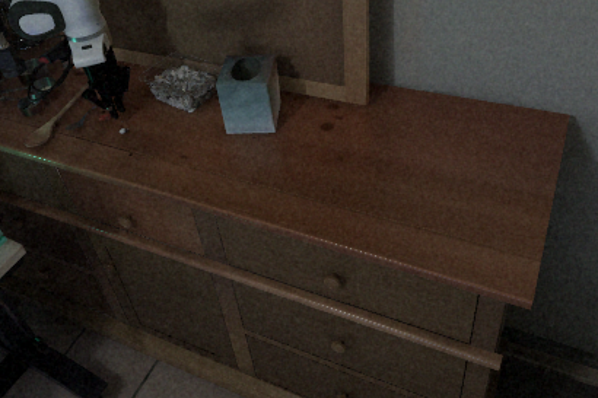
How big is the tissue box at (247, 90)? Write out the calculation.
Physical size ~ 17.7 cm
Edges: (245, 54), (251, 133)
Size in pixels = sqrt((251 - 245)**2 + (133 - 54)**2) = 79 px
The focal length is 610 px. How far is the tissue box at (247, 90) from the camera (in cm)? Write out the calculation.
Depth = focal length * physical size / size in pixels = 610 * 17.7 / 79 = 136.7 cm
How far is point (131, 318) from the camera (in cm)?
190.8
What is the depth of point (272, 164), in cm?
125.3
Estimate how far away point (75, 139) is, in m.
1.415
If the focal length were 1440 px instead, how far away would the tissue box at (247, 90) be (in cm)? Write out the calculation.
Depth = focal length * physical size / size in pixels = 1440 * 17.7 / 79 = 322.6 cm
